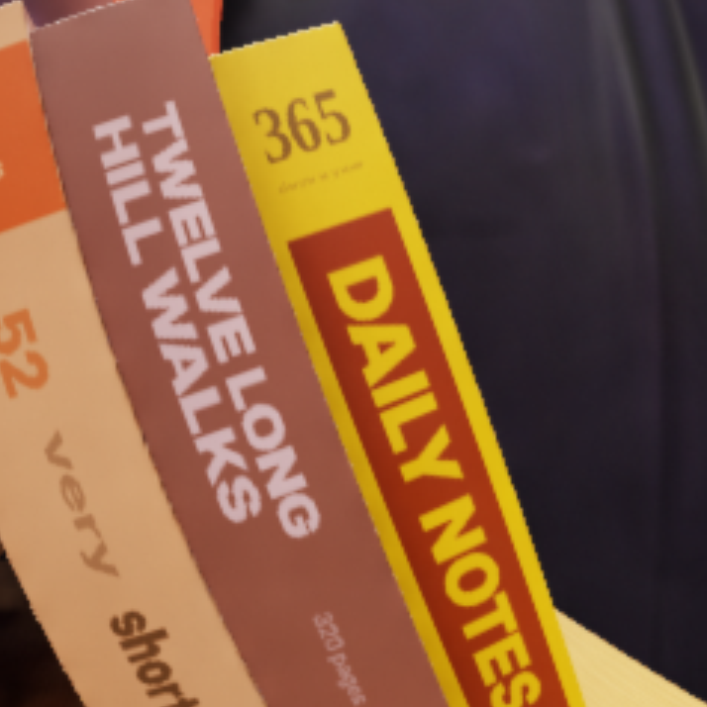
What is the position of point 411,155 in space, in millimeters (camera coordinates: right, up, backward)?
(61, 208, -659)

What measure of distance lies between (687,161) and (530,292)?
0.823ft

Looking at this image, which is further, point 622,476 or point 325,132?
point 622,476

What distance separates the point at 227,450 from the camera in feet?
0.430

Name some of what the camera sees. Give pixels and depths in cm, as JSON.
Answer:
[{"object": "tan book", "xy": [16, 381], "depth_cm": 12.2}, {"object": "brown book", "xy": [212, 402], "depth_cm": 13.1}]

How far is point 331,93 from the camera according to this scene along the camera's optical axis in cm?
15.5

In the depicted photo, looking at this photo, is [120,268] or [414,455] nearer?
[120,268]

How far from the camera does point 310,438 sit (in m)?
0.134

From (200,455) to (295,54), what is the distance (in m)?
0.102

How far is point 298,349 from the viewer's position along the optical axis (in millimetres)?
134

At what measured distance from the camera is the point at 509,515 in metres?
0.165

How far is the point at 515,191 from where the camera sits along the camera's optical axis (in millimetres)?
706

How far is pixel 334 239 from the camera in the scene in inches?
6.13

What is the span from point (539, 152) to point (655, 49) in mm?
210

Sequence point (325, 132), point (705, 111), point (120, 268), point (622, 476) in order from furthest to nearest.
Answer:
1. point (622, 476)
2. point (705, 111)
3. point (325, 132)
4. point (120, 268)

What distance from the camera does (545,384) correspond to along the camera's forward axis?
2.450 ft

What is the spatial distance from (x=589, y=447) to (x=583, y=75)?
45.9 centimetres

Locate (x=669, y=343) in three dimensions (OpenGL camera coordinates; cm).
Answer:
(37.1, 0.5, -70.1)
